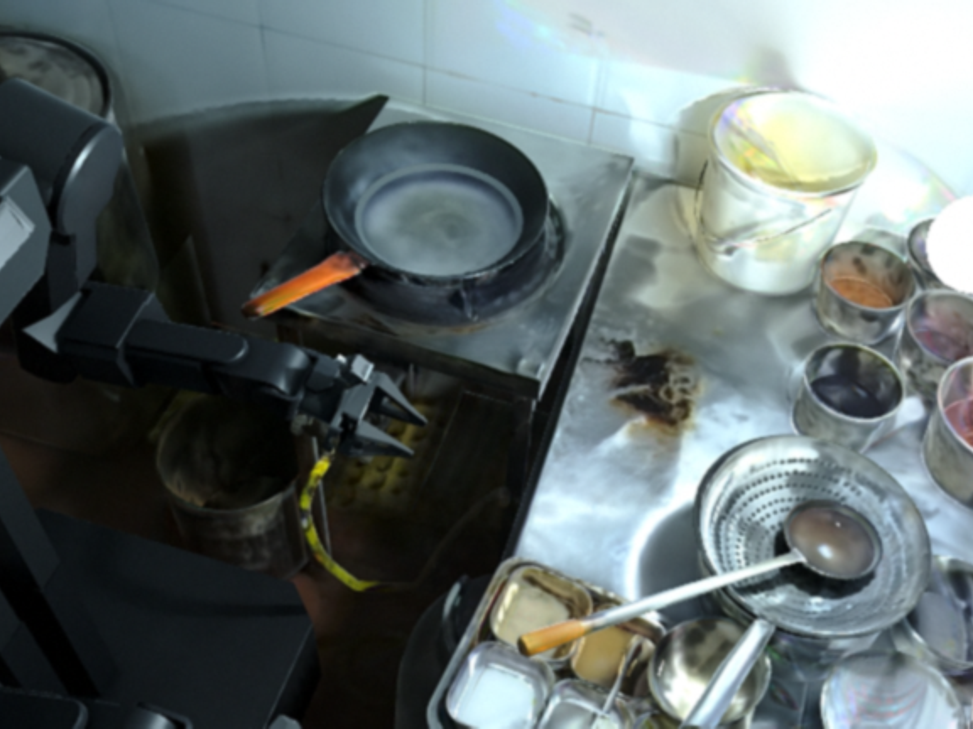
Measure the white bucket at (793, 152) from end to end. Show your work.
Physical span: about 31.5 cm
Endpoints: (719, 278), (817, 98)
Span in the image = sqrt((817 - 719)^2 + (278 - 98)^2) = 205 px
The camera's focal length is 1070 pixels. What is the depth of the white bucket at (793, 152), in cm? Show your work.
Distance = focal length * physical span / span in the image = 1070 * 31.5 / 205 = 164.4 cm
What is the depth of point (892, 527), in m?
1.273
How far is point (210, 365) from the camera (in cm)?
126.2
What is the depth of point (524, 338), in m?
1.500
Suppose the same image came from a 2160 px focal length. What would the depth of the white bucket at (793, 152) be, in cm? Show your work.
Distance = focal length * physical span / span in the image = 2160 * 31.5 / 205 = 331.9 cm
